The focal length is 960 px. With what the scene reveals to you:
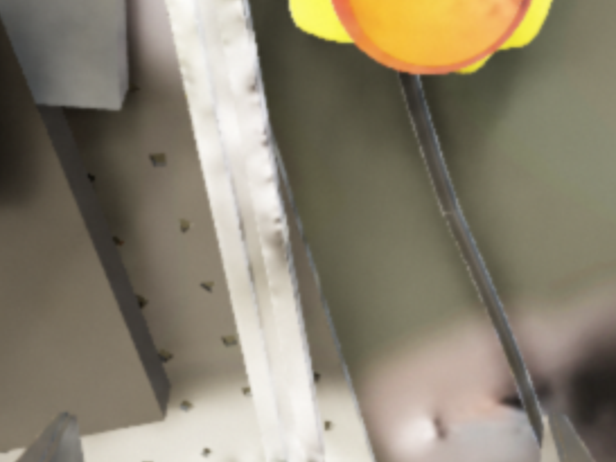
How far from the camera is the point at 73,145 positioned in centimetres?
31.7

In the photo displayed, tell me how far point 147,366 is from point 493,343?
5.30 inches

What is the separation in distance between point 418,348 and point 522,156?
88 millimetres

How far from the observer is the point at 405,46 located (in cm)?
19.0

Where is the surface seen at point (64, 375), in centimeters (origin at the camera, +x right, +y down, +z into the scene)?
(-8.5, 5.1, 33.9)

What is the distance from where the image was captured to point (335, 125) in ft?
1.081

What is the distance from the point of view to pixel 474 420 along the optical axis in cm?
39.4

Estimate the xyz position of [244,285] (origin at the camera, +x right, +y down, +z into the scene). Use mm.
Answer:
(-21, 18, 317)

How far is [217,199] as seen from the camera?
0.302 metres

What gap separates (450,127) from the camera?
0.330 meters

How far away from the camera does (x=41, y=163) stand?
30.0 centimetres

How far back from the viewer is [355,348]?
14.74 inches

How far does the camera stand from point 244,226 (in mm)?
313

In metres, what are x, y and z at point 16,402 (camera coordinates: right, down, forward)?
(-0.103, 0.061, 0.345)
